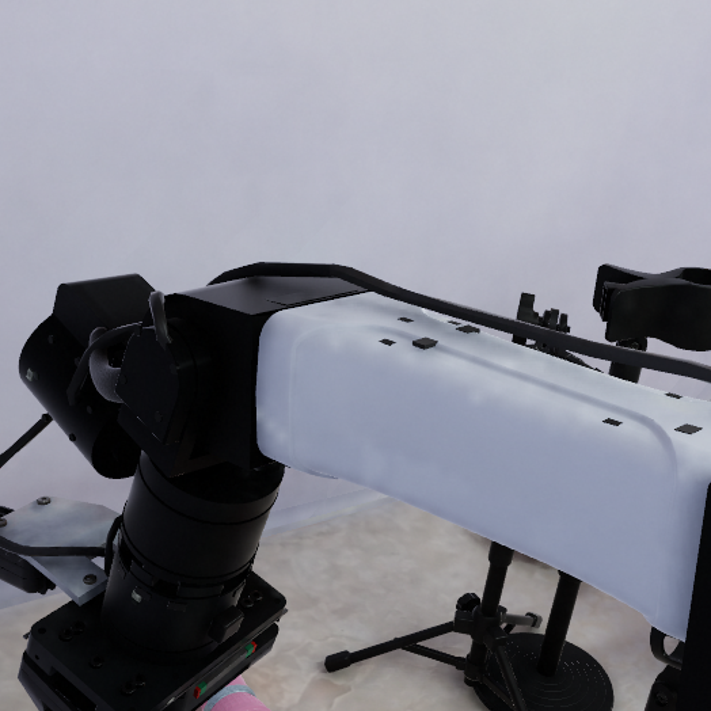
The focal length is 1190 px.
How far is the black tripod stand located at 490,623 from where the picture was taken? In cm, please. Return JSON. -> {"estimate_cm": 84.8}
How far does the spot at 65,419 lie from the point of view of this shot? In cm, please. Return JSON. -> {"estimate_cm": 50.6}
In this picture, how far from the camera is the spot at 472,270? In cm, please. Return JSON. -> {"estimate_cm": 111.0}
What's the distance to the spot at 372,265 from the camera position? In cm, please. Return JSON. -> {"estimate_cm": 103.5}
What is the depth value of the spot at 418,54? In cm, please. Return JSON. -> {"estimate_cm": 97.1}
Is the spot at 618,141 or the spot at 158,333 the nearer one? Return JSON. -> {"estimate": "spot at 158,333"}
